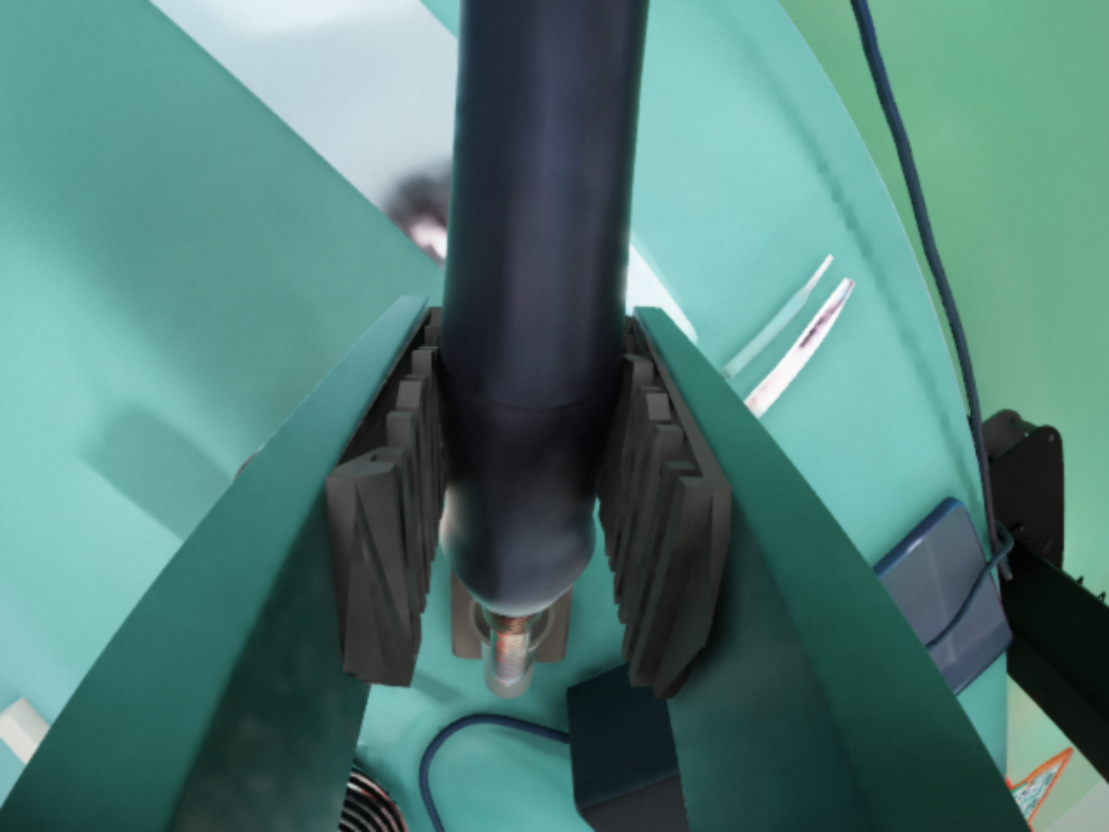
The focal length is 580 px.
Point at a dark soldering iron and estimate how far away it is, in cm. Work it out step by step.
Position in the image: (518, 259)
Opposite edges: (449, 206), (630, 217)
Size in the image = √((630 - 449)² + (217 - 206)²) = 181 px
Real size ≈ 1.6 cm
Distance = focal length · real size / size in the image = 580 · 1.6 / 181 = 5.1 cm
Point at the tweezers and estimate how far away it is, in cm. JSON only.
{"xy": [782, 378], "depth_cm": 24.9}
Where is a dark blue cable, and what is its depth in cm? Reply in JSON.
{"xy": [423, 784], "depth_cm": 31.9}
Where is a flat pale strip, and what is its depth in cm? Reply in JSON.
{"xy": [369, 39], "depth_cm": 21.5}
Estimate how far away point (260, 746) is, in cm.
2.4
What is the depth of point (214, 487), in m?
0.27
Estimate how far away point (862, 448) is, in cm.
26.3
